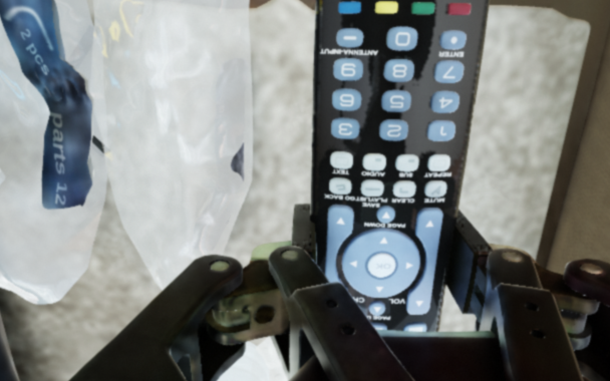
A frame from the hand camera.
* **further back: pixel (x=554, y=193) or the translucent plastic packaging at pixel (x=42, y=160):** Pixel (x=554, y=193)
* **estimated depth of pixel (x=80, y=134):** 23.0 cm
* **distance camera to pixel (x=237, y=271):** 11.4 cm
